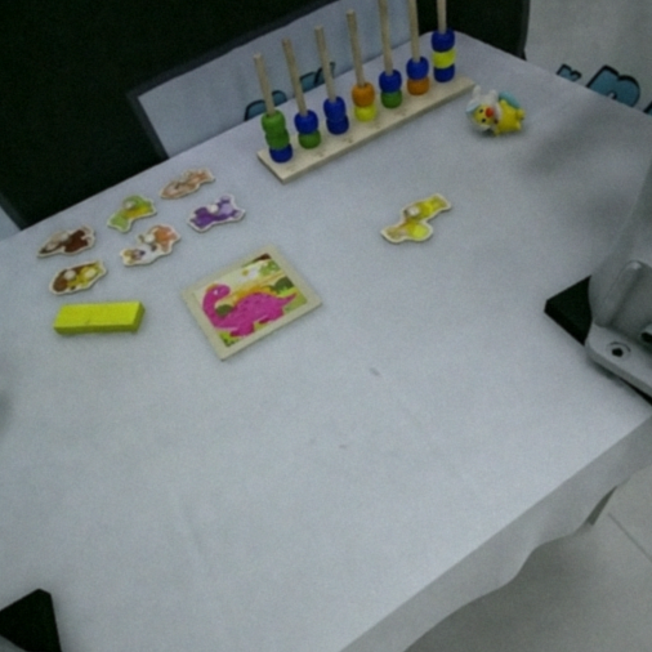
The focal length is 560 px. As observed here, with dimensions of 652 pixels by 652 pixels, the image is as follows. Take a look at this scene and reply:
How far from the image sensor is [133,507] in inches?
17.11

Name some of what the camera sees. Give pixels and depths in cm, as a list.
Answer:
- wooden dinosaur puzzle board [200, 316]: 54.7 cm

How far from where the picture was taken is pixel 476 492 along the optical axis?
1.310 ft

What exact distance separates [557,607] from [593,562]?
0.11 meters

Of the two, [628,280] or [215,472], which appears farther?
[215,472]

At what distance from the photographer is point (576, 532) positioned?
3.492ft

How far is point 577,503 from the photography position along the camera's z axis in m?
0.44

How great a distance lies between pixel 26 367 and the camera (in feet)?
1.79

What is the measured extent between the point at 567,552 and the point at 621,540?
10.2 centimetres

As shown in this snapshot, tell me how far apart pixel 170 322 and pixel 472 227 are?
32.0 centimetres

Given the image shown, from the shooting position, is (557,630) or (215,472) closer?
(215,472)

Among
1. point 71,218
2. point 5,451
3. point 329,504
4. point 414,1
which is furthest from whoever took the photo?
point 71,218

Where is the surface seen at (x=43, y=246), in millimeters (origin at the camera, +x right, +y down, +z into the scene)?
(-338, -95, 661)

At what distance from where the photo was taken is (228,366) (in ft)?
1.66

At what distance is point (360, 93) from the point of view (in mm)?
674

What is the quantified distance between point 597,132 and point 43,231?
26.21 inches

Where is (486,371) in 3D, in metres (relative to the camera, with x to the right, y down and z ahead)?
(0.132, 0.038, 0.461)

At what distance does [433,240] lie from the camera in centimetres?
56.7
